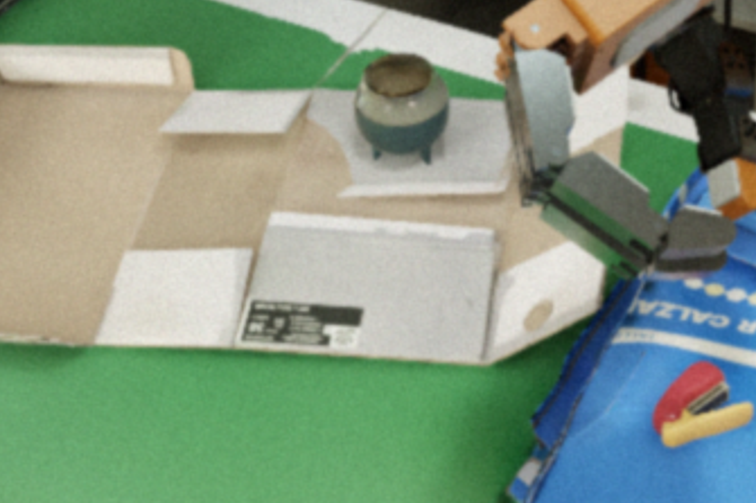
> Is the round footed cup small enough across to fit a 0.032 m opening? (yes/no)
no
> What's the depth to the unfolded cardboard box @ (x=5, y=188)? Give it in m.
It's roughly 1.37 m from the lens.
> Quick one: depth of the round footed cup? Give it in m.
Looks like 1.31 m.
